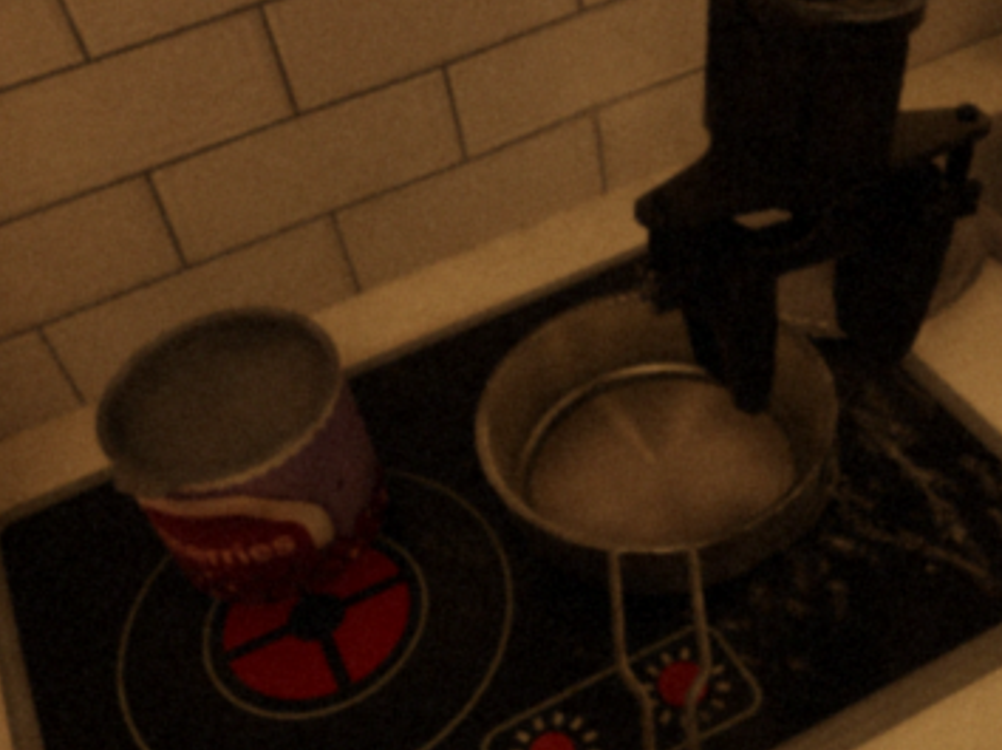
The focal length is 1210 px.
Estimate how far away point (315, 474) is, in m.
0.314
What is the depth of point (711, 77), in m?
0.306
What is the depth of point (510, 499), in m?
0.313
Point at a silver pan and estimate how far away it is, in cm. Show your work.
Location: (584, 491)
Opposite edges: (481, 466), (750, 571)
Size in the image = sqrt((750 - 481)**2 + (571 - 466)**2) = 289 px
True size ~ 7.6 cm
Depth = focal length * true size / size in the image = 1210 * 7.6 / 289 = 31.8 cm
